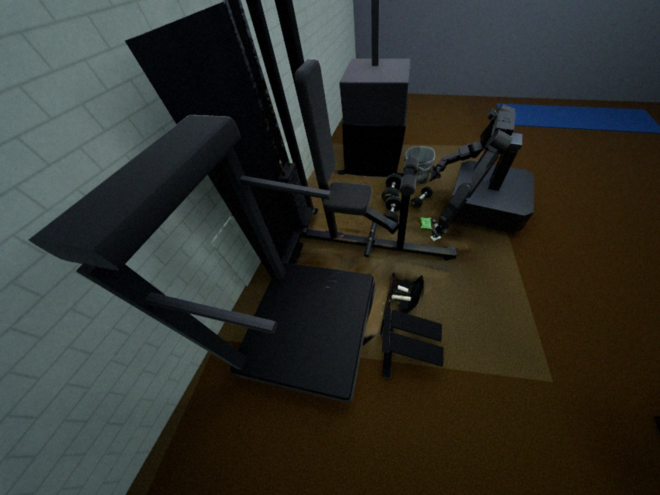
Between point (289, 193) and the black exercise machine at (415, 349), the one more in the foreground is the black exercise machine at (415, 349).
Comparing how far point (219, 21) and point (362, 366) are from the camera, the farther is point (362, 366).
Relative to the camera, point (429, 262) sits at a depth of 6.3 feet.
Depth-wise, of point (538, 330) and point (587, 408), the nearer is point (587, 408).
